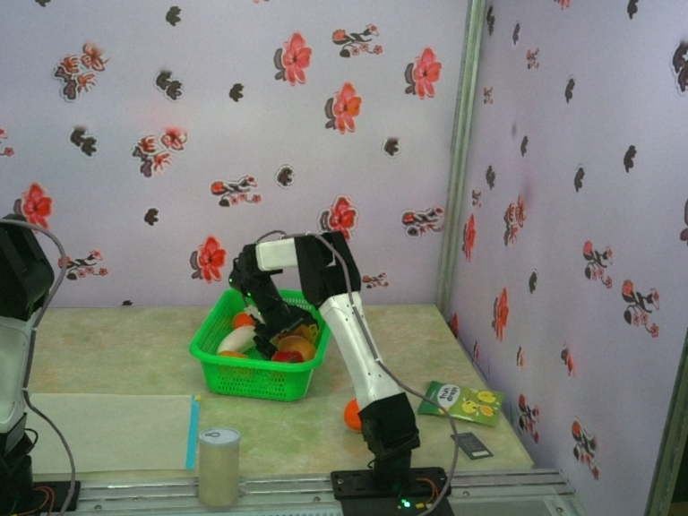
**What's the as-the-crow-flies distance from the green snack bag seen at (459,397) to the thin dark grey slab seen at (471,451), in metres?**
0.16 m

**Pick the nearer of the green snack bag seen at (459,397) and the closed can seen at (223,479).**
the closed can

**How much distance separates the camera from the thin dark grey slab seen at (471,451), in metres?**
1.54 m

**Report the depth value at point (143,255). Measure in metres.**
2.04 m

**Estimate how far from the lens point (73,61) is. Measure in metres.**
1.86 m

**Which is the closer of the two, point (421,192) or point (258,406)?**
point (258,406)

